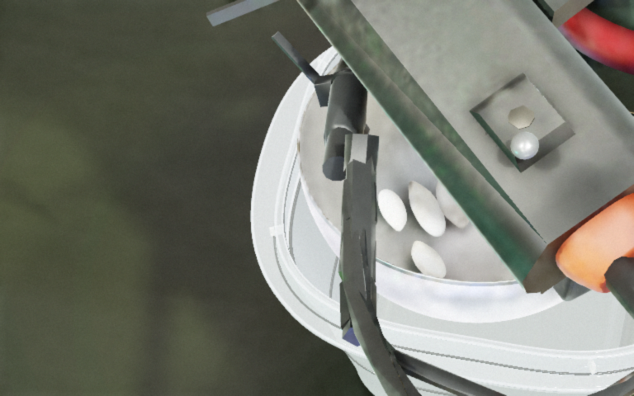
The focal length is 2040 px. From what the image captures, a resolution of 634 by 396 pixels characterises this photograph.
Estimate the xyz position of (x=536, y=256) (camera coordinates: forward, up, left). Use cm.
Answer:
(45.6, -1.3, -4.9)

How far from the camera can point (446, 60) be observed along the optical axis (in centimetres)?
47.8

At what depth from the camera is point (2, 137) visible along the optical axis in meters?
0.834

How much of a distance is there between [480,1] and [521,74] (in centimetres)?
2.3

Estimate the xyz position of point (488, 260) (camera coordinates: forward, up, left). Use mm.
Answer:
(730, -22, -61)

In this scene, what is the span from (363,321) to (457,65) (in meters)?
0.067

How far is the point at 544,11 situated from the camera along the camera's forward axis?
492 millimetres

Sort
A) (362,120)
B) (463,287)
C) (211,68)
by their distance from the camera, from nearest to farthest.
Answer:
1. (362,120)
2. (463,287)
3. (211,68)

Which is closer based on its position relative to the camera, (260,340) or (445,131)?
(445,131)

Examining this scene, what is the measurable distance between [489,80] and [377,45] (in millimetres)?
30

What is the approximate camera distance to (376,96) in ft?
1.606

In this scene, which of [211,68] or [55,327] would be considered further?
[211,68]

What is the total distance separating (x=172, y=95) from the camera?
0.846m

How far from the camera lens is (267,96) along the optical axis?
844mm

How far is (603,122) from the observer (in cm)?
46.3

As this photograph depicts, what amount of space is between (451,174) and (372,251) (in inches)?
1.01

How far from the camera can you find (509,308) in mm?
665

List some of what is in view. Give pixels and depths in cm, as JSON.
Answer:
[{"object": "seed", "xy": [418, 200], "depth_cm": 73.8}]
